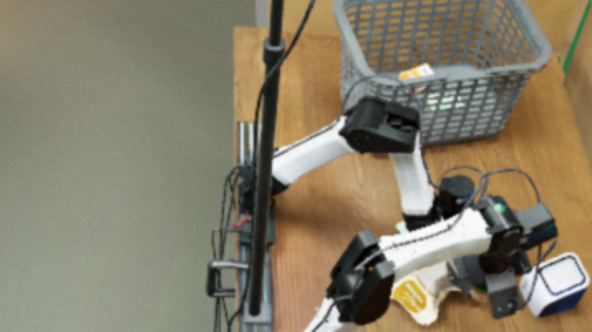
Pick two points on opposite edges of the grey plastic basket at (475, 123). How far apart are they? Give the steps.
True size ≈ 46.5 cm
Opposite edges: (340, 72), (551, 53)
Apparent size = √((551 - 340)² + (72 - 53)²) = 212 px
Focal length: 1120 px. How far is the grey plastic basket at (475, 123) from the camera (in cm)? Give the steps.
Depth = focal length × true size / apparent size = 1120 × 46.5 / 212 = 245.7 cm
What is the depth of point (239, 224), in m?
2.226
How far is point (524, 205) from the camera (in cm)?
248.1
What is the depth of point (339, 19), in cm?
235.9
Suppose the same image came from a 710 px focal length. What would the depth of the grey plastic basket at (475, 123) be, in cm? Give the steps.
Depth = focal length × true size / apparent size = 710 × 46.5 / 212 = 155.7 cm
